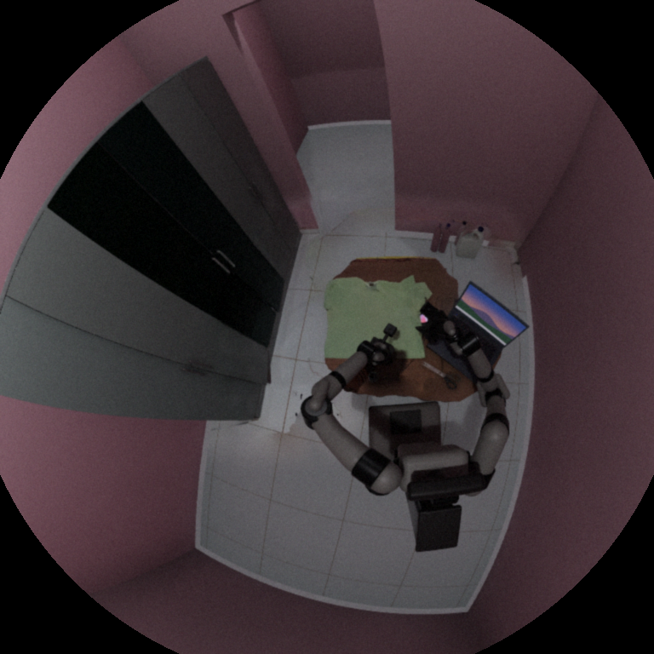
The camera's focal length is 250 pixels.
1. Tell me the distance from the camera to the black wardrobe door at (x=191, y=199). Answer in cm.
About 92.8 cm.
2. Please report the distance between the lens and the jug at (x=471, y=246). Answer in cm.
About 171.4 cm.
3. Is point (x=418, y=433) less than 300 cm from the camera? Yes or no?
Yes.
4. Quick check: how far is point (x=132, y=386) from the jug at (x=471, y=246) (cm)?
About 236.0 cm.
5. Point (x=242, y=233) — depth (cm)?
About 139.0 cm.
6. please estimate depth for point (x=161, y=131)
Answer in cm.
About 64.2 cm.
